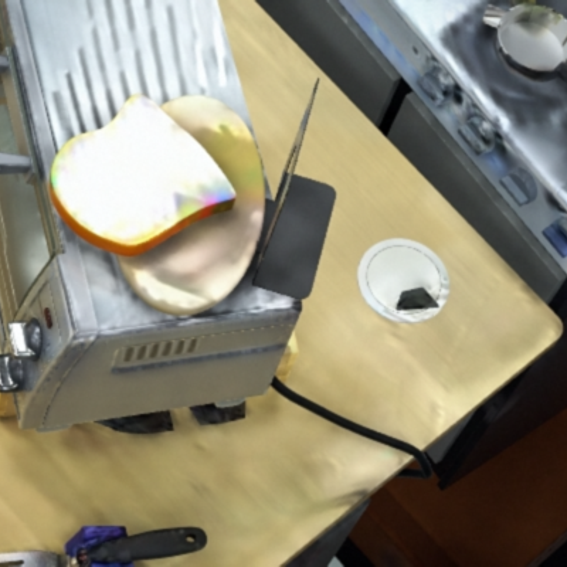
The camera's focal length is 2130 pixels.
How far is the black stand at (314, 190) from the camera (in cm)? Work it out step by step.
Physical size ≈ 4.9 cm
Endpoints: (280, 181), (335, 196)
Size in pixels = sqrt((335 - 280)^2 + (196 - 181)^2) = 57 px
Distance from the camera = focal length * physical size / size in pixels = 2130 * 4.9 / 57 = 183.1 cm
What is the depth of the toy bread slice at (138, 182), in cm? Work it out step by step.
Physical size ≈ 13.4 cm
Endpoints: (71, 229), (197, 141)
Size in pixels = sqrt((197 - 71)^2 + (229 - 141)^2) = 154 px
Distance from the camera = focal length * physical size / size in pixels = 2130 * 13.4 / 154 = 185.3 cm
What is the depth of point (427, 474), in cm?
205.2
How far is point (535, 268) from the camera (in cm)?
229.6
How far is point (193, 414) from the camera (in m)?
1.999
